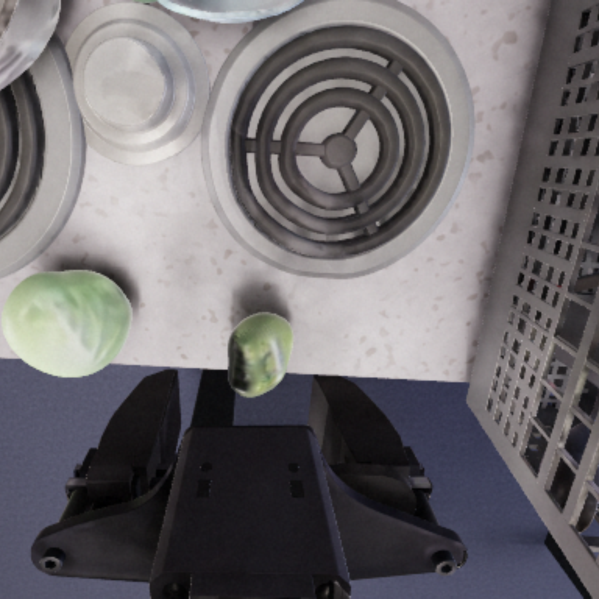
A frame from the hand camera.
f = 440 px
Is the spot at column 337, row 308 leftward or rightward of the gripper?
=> right
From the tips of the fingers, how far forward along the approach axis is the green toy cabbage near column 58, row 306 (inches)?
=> 1 inch
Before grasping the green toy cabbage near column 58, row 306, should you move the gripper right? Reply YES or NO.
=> NO
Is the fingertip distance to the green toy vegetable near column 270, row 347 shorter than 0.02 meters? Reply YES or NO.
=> NO
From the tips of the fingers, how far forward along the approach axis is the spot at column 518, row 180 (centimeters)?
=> 7 centimeters
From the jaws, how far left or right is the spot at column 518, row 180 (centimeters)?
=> right by 12 centimeters
